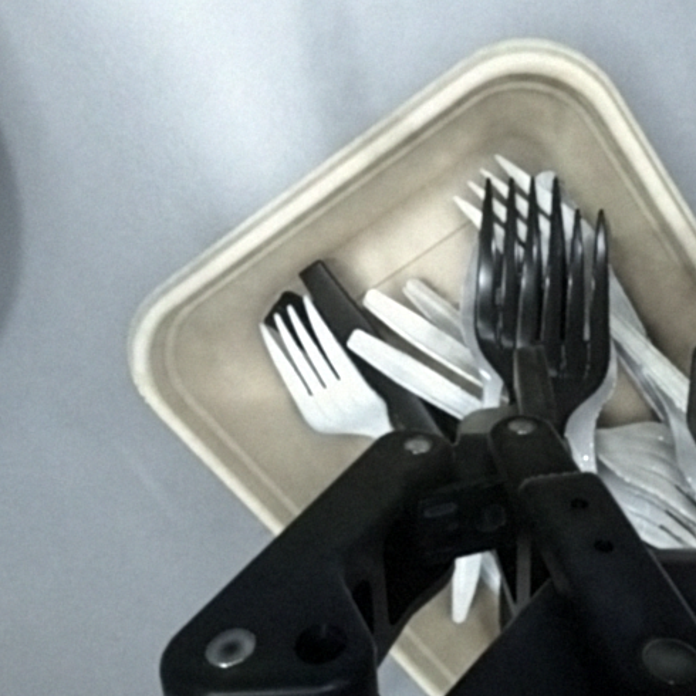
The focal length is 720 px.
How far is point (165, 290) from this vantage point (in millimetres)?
200

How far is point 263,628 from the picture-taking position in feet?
0.285

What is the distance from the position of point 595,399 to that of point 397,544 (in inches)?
5.07

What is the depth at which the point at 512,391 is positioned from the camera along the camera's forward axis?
0.733 ft

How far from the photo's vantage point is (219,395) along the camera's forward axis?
0.223 metres

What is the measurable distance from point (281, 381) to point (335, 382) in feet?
0.064

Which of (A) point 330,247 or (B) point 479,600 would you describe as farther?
(B) point 479,600

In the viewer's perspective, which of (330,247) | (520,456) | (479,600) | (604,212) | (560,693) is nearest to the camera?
(560,693)

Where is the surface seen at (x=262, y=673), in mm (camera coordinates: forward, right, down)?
(81, -9, 35)

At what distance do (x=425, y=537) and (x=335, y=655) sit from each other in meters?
0.038

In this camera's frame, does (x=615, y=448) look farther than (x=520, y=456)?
Yes

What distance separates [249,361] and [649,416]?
5.47 inches

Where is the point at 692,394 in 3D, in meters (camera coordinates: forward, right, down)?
(0.159, 0.081, 0.011)

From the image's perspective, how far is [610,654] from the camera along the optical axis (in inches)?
2.82

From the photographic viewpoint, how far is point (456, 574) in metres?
0.245

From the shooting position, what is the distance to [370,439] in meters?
0.257

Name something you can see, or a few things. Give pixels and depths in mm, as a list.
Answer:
- black plastic fork [577,371]: 202 mm
- white plastic fork [655,449]: 227 mm

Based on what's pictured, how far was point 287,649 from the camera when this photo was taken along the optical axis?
0.083 meters
